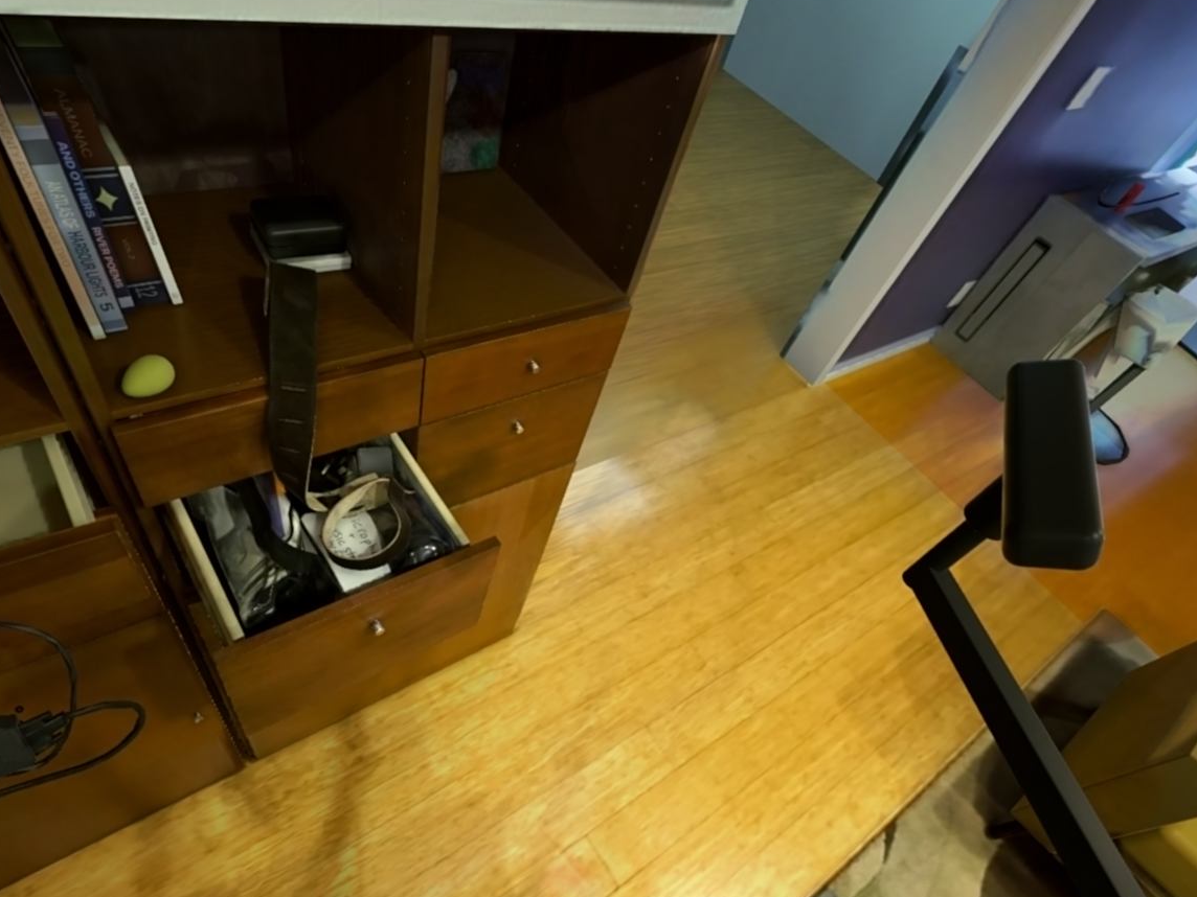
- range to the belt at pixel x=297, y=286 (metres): 0.75
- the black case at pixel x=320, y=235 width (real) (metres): 0.11
